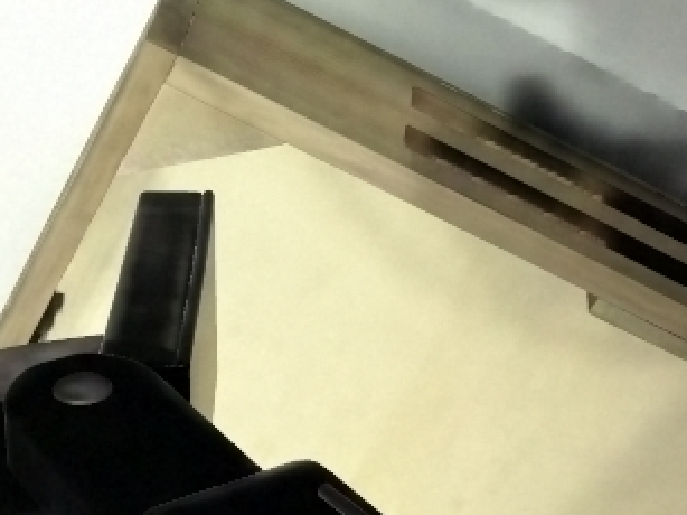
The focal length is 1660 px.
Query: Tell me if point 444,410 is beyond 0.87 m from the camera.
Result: No
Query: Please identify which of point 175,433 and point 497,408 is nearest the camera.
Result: Point 175,433
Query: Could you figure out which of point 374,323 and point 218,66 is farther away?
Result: Point 374,323
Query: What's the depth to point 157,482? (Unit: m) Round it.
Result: Roughly 0.11 m
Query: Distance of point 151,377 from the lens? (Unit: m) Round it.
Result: Roughly 0.12 m
